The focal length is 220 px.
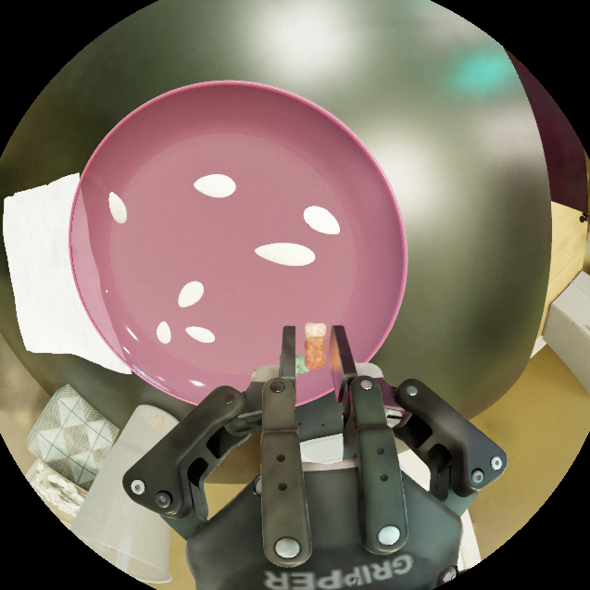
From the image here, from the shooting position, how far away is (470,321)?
0.438 feet

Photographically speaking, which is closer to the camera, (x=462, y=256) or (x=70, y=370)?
(x=462, y=256)

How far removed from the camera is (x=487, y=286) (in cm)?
11.9

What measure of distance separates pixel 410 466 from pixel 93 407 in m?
1.880

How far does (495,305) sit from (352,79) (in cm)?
18.1

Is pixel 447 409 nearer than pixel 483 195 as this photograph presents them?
Yes

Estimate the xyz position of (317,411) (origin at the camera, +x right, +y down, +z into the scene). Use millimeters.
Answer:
(19, 102, 177)

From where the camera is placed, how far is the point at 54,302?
0.120m

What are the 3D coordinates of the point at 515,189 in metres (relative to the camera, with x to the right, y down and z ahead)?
(0.146, -0.070, 0.084)

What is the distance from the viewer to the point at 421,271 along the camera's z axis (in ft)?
0.375

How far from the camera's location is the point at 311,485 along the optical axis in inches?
1.91

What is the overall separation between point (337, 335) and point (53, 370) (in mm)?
400

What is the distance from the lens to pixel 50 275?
10.7 centimetres

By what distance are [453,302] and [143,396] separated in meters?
0.285

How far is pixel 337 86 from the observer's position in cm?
6.9

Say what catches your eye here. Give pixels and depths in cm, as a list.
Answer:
- pumpkin seed (318, 223): 9.7 cm
- orange sweet (318, 348): 12.4 cm

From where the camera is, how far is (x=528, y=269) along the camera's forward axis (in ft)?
0.366

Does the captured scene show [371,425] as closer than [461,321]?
Yes
